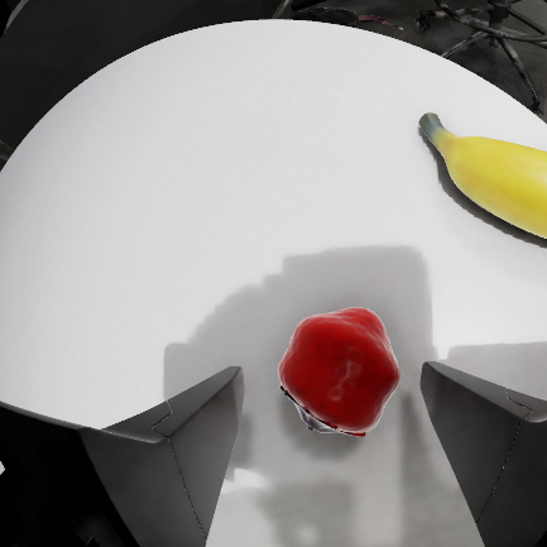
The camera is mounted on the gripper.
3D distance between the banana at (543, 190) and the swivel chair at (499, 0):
1.132 m
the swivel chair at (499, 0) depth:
0.566 m
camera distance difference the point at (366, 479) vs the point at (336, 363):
0.026 m
